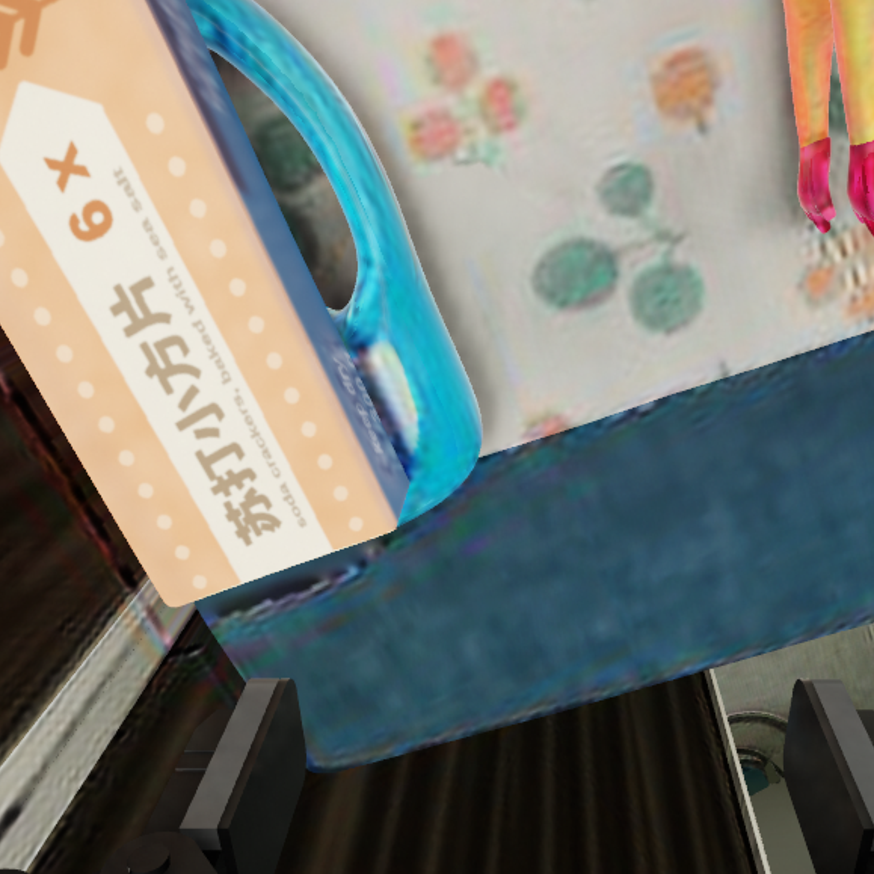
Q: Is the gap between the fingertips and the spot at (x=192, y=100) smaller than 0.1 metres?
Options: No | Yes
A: No
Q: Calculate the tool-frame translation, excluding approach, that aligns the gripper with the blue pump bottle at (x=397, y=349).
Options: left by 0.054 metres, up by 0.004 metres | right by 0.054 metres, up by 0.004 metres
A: left by 0.054 metres, up by 0.004 metres
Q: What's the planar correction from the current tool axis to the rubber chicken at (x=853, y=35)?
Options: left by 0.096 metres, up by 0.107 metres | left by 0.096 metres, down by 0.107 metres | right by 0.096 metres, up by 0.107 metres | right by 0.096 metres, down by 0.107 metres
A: right by 0.096 metres, up by 0.107 metres
